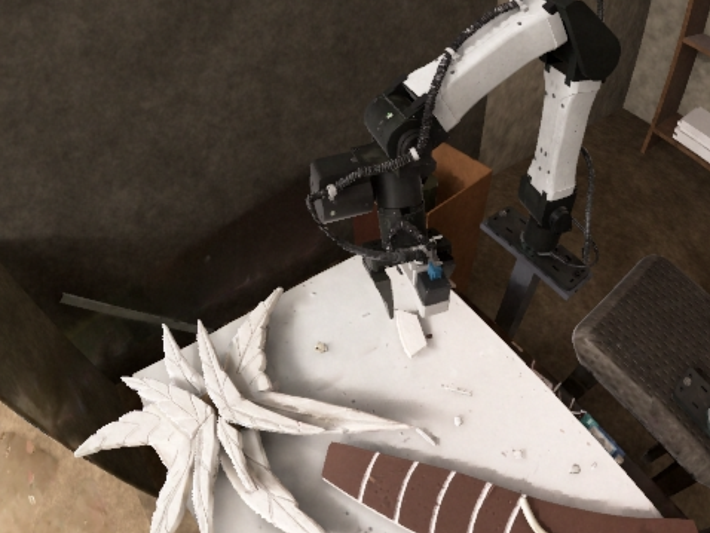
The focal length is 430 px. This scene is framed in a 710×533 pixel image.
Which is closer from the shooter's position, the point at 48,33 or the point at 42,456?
the point at 48,33

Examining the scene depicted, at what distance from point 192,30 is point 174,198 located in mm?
386

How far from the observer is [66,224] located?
0.785 meters

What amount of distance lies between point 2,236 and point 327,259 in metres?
0.968

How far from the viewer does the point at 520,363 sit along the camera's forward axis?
22.74 inches

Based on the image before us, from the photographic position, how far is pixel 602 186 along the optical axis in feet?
5.461

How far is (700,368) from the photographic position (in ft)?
1.792

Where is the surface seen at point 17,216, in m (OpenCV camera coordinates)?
(-0.690, -0.114, 0.695)

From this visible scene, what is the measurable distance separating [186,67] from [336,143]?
47.1 centimetres

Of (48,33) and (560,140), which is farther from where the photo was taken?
(48,33)

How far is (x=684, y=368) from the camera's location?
1.806 ft

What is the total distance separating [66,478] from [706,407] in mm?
1741

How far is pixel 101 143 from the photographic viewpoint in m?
0.739

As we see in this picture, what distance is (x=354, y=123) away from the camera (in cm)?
111.9

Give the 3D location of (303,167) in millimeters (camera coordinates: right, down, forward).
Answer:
(-133, -262, 1112)

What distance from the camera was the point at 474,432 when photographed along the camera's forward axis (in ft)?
1.693

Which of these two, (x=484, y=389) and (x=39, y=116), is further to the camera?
(x=39, y=116)
